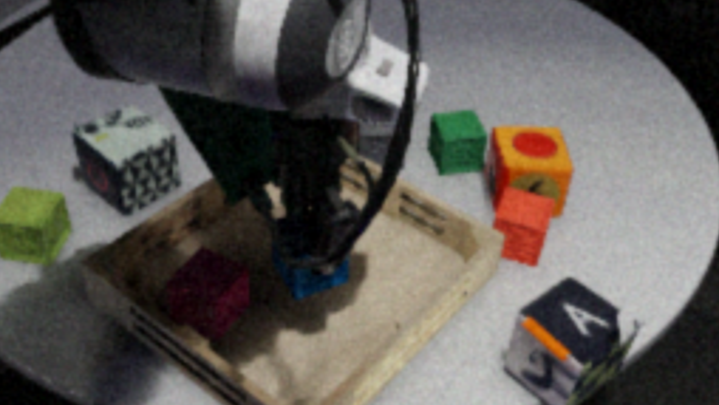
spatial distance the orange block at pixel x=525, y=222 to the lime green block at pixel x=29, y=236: 19.6 in
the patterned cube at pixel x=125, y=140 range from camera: 34.4 in
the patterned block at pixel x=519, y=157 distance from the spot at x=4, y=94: 25.8 in
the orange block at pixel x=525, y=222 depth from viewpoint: 33.5 in
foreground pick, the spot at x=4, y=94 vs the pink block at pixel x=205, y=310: the pink block at pixel x=205, y=310
